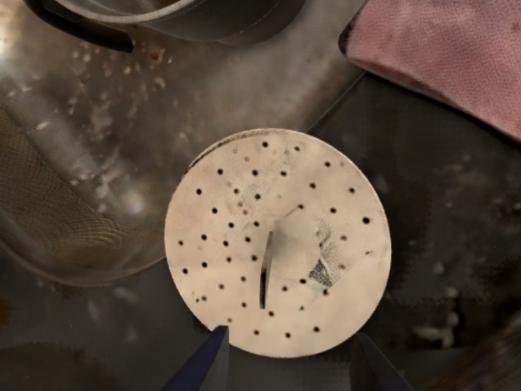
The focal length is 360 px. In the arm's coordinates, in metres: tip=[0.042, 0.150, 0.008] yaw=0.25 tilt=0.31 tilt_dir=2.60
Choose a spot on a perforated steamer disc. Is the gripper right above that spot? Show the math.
Perforated steamer disc: pixel (295, 243)
Spot straight below the gripper: (328, 248)
Offset right in the picture ≈ -0.016 m
Offset up in the picture ≈ 0.001 m
Picture right, in the arm's axes = (cos(yaw), sin(yaw)) = (cos(0.25), sin(0.25)) = (0.969, 0.247)
Picture up, in the arm's axes = (-sin(yaw), cos(yaw)) = (-0.247, 0.969)
Move = offset right * picture right + offset up * picture up = -0.016 * (0.969, 0.247) + 0.001 * (-0.247, 0.969) = (-0.016, -0.003) m
New position = tip + move = (0.042, 0.150) + (-0.016, -0.003) = (0.026, 0.147) m
Distance to move = sqrt((-0.016)^2 + (-0.003)^2) = 0.016 m
Lined up (within 0.02 m)? 0.016 < 0.02, so yes
